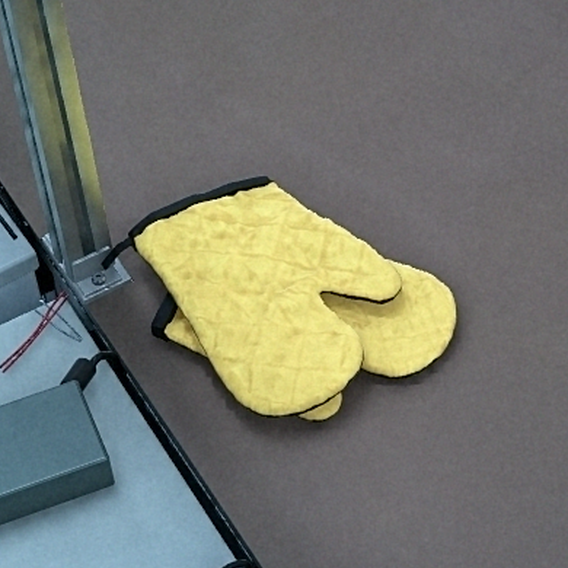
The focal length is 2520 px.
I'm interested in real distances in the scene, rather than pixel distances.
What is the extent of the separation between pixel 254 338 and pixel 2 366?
0.213 metres

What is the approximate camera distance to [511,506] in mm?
1891

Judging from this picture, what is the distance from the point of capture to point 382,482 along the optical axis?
1914 mm

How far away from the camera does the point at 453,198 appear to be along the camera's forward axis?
6.865 feet

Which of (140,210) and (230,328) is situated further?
(140,210)

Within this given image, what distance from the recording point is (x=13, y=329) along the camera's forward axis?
2.052 m

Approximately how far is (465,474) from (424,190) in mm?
293

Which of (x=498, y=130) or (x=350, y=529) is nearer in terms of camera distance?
(x=350, y=529)

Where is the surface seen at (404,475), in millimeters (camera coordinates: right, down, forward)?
(91, 146, 1917)

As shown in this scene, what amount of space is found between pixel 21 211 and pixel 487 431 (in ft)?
1.501

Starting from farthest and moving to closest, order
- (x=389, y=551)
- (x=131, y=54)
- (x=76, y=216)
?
(x=131, y=54)
(x=76, y=216)
(x=389, y=551)

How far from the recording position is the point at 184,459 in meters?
1.979

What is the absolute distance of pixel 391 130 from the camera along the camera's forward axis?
84.59 inches

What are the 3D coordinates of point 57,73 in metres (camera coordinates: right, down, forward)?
(-0.171, -0.159, 1.895)

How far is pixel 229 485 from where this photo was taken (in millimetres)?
1925

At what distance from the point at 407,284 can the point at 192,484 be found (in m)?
0.235

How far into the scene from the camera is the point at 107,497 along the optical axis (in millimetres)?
1937
